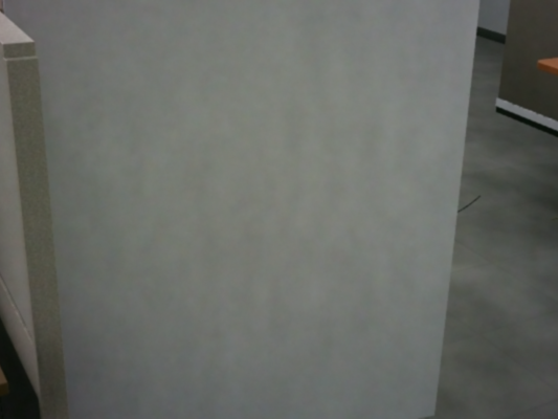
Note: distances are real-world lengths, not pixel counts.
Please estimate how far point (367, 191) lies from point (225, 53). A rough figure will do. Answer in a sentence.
The distance of point (367, 191) from point (225, 53) is about 0.6 meters.
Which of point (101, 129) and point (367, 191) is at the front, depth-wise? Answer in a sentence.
Of point (101, 129) and point (367, 191), nearest the camera position is point (101, 129).
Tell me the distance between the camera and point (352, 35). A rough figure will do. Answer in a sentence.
The depth of point (352, 35) is 2.2 meters.
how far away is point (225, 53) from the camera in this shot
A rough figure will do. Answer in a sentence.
The distance between the lens and point (225, 53) is 2.1 meters.
